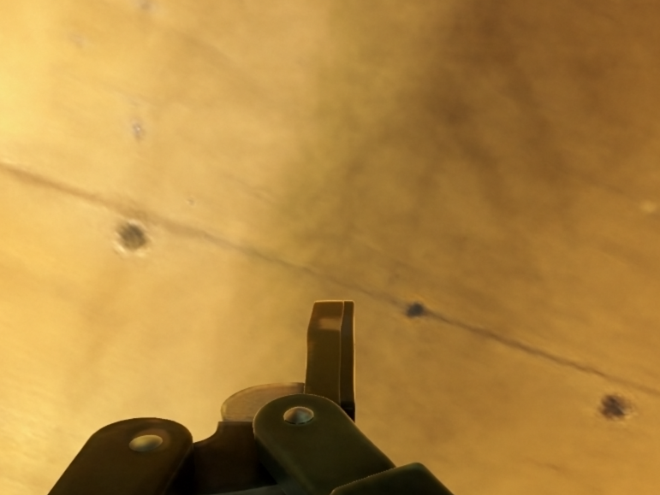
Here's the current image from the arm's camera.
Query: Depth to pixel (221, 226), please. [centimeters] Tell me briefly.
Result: It's 29.3cm away.
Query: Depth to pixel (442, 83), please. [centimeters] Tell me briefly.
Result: The depth is 28.1cm.
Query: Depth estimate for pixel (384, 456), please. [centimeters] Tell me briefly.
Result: About 11.1cm.
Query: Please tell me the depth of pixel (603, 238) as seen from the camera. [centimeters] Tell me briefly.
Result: About 28.8cm from the camera.
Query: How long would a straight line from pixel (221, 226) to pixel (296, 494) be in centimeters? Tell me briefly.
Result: They're about 18.9cm apart.
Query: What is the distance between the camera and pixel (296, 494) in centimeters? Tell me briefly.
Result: Looks like 10.9cm.
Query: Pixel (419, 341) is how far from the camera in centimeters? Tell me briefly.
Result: 29.7cm, roughly.
